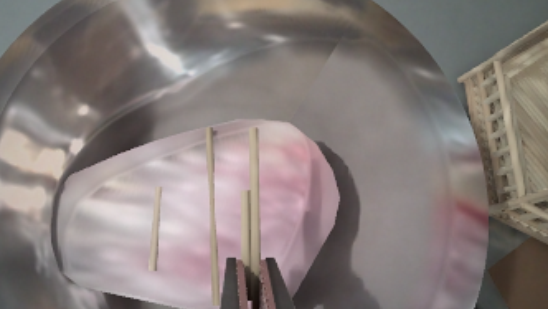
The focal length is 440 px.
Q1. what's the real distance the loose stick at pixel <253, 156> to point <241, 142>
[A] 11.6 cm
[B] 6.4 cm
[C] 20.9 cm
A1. B

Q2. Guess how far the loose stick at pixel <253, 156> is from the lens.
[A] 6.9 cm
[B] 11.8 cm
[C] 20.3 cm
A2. C

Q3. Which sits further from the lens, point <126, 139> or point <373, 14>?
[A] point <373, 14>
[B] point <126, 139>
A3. B

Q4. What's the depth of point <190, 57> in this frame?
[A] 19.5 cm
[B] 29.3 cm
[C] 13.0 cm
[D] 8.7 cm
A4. B

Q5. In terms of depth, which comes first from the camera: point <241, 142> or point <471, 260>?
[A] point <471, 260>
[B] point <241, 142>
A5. A

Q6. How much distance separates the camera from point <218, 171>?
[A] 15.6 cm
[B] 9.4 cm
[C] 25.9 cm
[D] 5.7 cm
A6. C

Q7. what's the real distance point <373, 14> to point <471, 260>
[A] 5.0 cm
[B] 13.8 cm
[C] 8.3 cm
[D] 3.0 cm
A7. B

